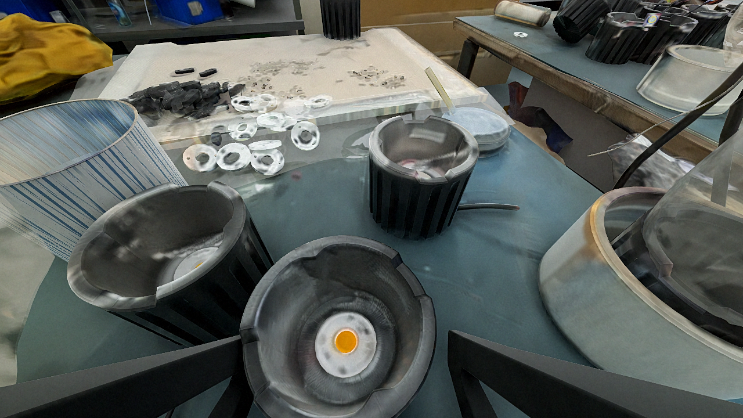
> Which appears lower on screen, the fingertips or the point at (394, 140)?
the fingertips
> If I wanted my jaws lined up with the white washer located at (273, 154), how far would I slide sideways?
7.3cm left
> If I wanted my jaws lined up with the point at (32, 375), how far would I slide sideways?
14.7cm left
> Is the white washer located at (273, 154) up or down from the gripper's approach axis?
up
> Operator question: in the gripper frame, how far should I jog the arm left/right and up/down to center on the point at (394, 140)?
2.0cm right, 9.3cm up
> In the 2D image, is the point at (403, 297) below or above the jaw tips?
above
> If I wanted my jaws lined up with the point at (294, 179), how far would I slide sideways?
5.6cm left
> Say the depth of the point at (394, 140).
about 16.8cm
